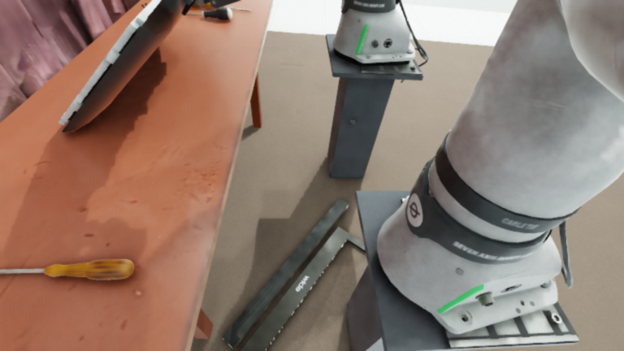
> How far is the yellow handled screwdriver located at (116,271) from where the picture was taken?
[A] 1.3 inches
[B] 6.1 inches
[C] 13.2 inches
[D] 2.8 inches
C
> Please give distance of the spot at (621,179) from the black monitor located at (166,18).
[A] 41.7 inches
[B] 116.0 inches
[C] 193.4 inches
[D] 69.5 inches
D
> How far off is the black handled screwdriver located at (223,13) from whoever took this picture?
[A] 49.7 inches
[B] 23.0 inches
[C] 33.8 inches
C
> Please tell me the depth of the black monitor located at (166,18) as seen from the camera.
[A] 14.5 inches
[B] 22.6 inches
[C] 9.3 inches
A
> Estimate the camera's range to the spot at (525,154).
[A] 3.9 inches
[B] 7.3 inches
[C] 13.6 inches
B
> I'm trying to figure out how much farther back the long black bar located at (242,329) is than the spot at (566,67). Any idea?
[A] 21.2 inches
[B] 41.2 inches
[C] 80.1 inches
A
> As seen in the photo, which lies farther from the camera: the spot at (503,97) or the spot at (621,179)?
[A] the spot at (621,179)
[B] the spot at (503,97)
A
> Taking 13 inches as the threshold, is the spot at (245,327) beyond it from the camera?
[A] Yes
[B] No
A
